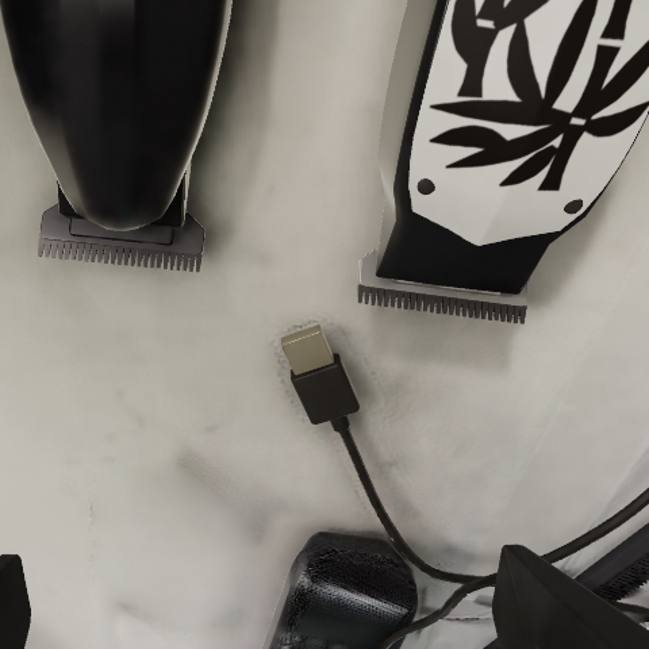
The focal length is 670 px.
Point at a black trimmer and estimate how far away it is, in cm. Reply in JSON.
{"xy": [162, 65], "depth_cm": 12.1}
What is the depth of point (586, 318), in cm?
18.5
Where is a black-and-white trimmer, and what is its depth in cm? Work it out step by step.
Pixel: (495, 168)
Opposite edges: (380, 130), (619, 168)
Size in the image = sqrt((619 - 380)^2 + (168 - 130)^2) = 242 px
Actual size ≈ 4.6 cm
Distance = focal length * actual size / size in the image = 670 * 4.6 / 242 = 12.7 cm
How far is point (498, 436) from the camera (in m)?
0.210
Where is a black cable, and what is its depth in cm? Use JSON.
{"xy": [315, 387], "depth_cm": 19.2}
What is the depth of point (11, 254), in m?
0.179
